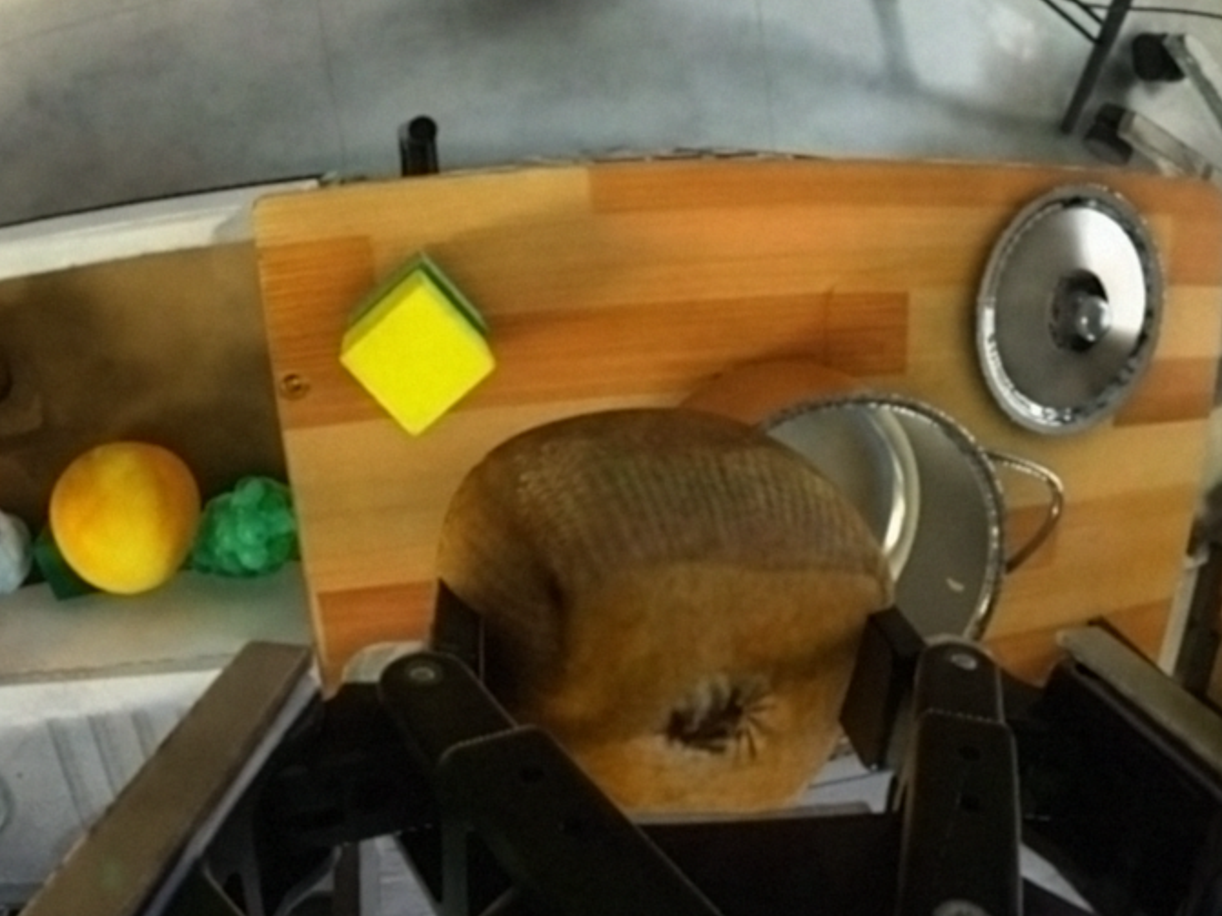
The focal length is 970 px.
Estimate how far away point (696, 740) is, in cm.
14.0
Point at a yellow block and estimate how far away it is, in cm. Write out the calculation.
Location: (416, 319)
Opposite edges: (372, 393), (459, 315)
Apparent size = sqrt((459 - 372)^2 + (393 - 315)^2) = 117 px
Real size: about 3.1 cm
Distance = focal length * real size / apparent size = 970 * 3.1 / 117 = 25.7 cm
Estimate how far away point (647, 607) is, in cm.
12.8
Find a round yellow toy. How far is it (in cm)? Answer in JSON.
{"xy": [124, 501], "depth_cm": 35.4}
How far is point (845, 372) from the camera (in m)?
0.32
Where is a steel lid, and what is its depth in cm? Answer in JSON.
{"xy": [1082, 361], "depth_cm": 32.6}
